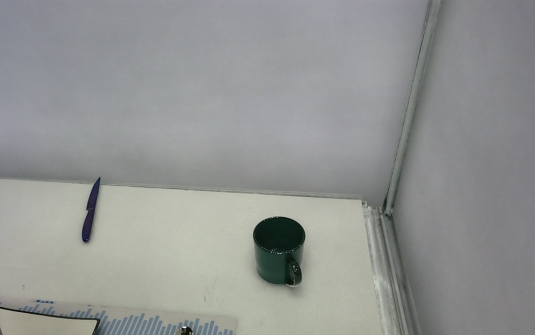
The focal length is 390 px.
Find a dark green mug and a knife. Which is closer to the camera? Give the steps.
Dark green mug: pixel (270, 233), depth ≈ 70.7 cm
Knife: pixel (85, 229), depth ≈ 77.8 cm
Depths: 70.7 < 77.8
Closer: dark green mug
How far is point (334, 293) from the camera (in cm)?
65.8
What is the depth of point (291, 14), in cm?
70.4
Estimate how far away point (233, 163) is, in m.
0.91
